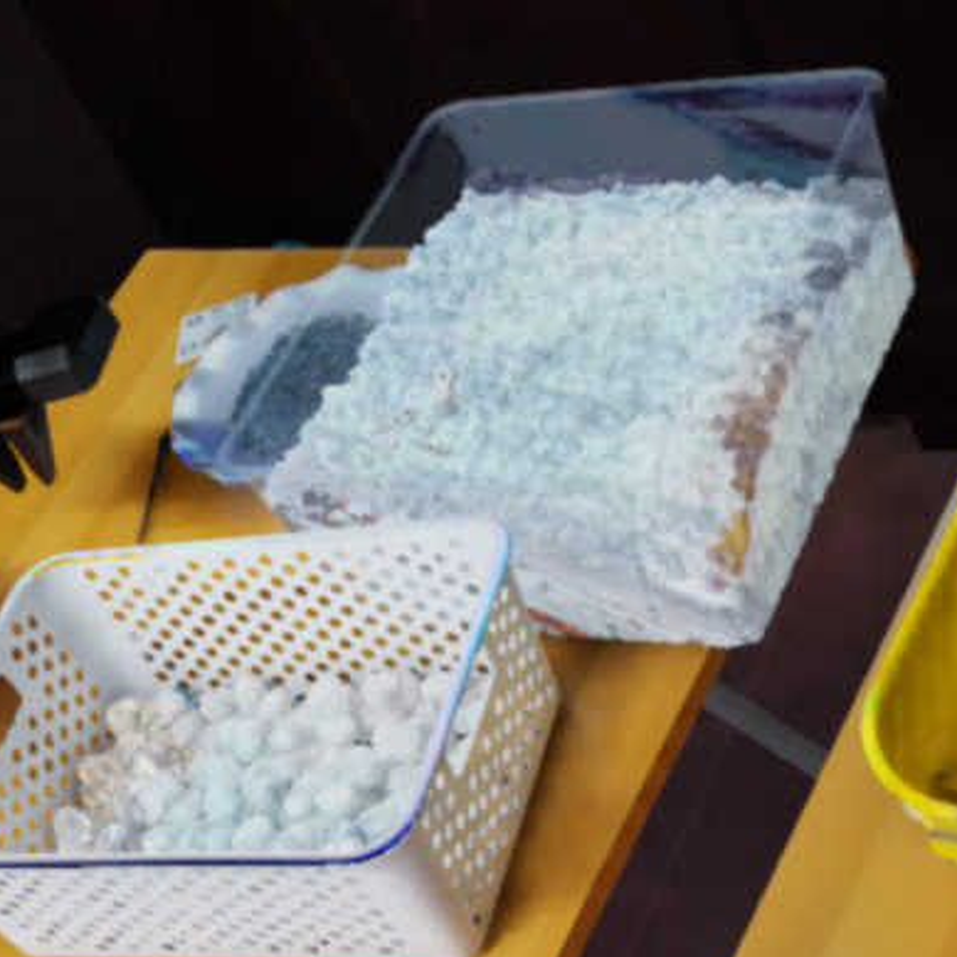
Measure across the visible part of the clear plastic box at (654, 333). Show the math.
Physical size ≈ 30.8 cm
Edge pixels: (367, 208), (855, 421)
Size in pixels = √((855 - 367)² + (421 - 208)²) = 532 px
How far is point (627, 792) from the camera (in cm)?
119.7
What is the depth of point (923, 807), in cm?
98.6
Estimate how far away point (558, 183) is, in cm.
143.3
